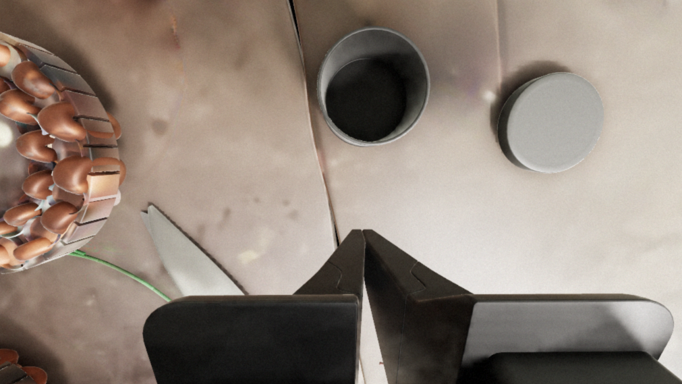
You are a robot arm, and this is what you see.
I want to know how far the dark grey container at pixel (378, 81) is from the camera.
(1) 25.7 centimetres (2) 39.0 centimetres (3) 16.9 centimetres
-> (3) 16.9 centimetres
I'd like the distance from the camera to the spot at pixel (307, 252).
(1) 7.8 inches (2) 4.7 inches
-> (1) 7.8 inches
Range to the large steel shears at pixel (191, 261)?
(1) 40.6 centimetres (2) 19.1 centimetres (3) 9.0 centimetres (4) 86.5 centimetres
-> (2) 19.1 centimetres
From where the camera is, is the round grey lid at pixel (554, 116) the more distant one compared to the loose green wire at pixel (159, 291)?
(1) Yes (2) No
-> (2) No
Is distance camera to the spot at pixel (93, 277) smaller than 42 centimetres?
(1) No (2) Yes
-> (2) Yes
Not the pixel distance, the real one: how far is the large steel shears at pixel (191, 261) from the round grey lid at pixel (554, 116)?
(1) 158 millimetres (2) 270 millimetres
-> (2) 270 millimetres
